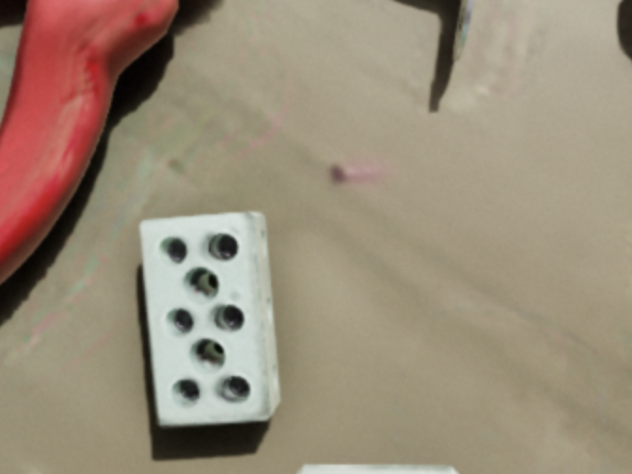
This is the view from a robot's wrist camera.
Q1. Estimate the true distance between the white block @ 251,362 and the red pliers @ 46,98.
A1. Roughly 57mm.

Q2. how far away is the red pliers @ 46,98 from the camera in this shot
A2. Maybe 145mm.

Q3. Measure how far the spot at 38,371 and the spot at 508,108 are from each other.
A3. Somewhere around 105mm.

